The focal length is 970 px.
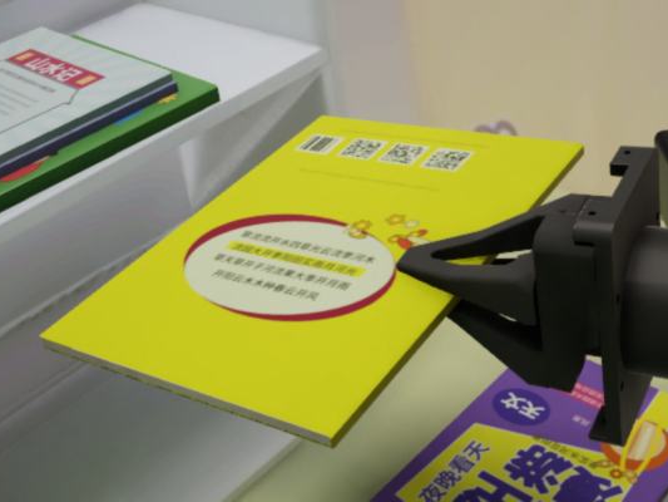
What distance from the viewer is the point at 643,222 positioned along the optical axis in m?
0.368

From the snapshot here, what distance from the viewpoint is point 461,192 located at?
1.531ft

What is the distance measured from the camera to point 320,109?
64.5 centimetres

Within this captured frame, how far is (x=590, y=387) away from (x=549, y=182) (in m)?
0.279

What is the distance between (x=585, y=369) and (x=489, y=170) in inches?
11.12

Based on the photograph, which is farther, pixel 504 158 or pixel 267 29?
pixel 267 29

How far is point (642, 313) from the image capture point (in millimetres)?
349

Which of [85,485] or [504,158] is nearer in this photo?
[504,158]

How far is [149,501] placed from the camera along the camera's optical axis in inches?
26.70

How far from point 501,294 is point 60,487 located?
1.468 feet

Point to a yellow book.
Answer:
(296, 236)

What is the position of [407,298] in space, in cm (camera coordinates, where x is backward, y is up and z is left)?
(-40.2, -1.9, -3.0)

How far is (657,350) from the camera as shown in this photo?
1.153 feet

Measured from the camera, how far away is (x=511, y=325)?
0.387m

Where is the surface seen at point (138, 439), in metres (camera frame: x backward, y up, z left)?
(-0.730, -0.142, 0.147)

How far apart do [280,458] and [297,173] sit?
27.0 centimetres

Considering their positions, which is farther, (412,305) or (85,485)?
(85,485)

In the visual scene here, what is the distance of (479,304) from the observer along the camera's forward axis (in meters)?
0.385
